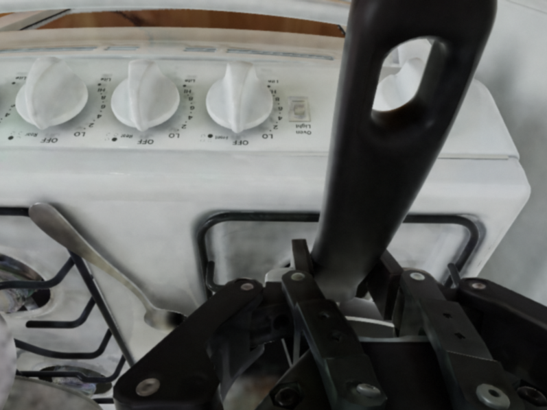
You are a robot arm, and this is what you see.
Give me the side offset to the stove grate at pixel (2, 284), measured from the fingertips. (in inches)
Left 10 inches.
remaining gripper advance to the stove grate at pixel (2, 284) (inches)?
3 inches.
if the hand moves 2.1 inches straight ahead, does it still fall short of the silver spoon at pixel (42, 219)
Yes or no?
Yes.
